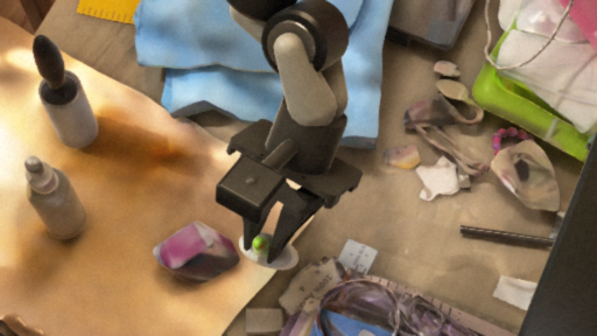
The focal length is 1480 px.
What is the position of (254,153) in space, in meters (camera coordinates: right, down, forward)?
(-0.036, -0.012, 1.208)

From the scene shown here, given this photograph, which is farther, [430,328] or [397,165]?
[397,165]

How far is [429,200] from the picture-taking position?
1417mm

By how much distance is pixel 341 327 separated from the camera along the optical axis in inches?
52.03

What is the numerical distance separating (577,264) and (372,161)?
1.345ft

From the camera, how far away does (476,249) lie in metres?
1.398

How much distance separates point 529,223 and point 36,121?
1.625ft

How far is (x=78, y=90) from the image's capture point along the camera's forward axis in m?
1.379

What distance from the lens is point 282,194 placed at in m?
1.164

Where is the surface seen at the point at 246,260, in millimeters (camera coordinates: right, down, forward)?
(-49, 88, 1403)

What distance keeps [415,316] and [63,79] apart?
15.19 inches

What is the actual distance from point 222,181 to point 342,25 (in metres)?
0.164

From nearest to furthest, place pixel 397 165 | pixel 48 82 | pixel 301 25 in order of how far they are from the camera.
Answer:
pixel 301 25, pixel 48 82, pixel 397 165

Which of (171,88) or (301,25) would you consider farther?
(171,88)

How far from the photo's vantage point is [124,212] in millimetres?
1430

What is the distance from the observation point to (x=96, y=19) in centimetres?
152.3

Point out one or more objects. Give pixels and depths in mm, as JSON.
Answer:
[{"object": "white figure cutout", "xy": [447, 177], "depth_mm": 1425}, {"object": "cylinder", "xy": [61, 97], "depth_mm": 1366}, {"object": "thin circular band", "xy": [351, 282], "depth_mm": 1335}]

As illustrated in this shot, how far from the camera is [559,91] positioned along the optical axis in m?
1.413
